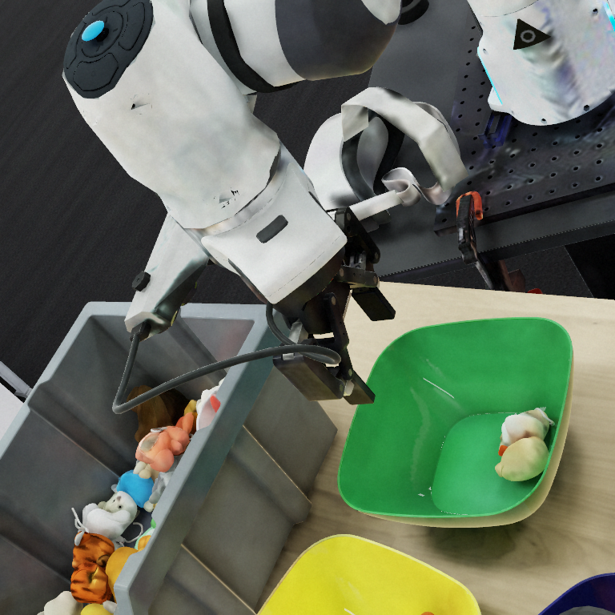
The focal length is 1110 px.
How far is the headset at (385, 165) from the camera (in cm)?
121.1
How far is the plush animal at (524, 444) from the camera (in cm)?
95.6
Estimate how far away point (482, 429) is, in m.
1.005
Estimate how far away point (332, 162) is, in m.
1.295
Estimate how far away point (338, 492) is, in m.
1.054
